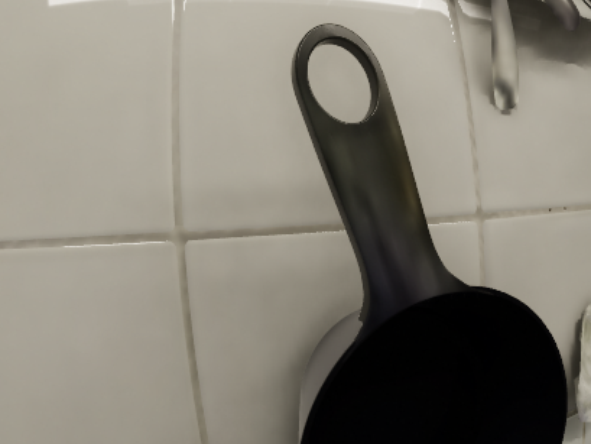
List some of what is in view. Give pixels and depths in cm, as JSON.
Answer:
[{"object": "black pan-shaped container", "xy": [470, 383], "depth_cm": 13.5}]

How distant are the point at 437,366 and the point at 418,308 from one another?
0.023 meters

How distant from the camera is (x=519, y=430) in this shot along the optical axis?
0.120 m

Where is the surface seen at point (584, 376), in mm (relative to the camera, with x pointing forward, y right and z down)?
(153, 132, 73)

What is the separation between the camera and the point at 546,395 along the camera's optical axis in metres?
0.111

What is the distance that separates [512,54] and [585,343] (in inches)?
5.31

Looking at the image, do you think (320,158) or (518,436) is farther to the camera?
(518,436)

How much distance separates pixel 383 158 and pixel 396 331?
0.062m

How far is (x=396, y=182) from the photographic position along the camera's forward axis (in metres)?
0.094

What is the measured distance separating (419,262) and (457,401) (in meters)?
0.074

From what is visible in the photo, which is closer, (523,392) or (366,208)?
(366,208)

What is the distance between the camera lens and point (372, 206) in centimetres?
9.3

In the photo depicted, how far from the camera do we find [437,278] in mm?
95

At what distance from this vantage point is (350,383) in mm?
125

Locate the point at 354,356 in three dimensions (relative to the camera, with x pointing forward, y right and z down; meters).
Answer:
(0.126, 0.018, 0.042)

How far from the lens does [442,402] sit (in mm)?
132

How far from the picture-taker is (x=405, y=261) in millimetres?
93
